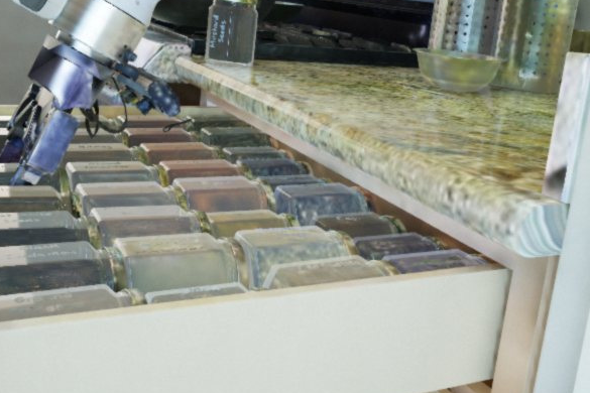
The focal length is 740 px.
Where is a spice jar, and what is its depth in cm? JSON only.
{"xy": [237, 45], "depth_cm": 107.7}
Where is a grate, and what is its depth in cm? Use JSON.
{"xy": [354, 52], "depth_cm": 129.3}
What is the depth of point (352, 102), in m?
0.857
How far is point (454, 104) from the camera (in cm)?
93.1
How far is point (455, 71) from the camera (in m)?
1.044
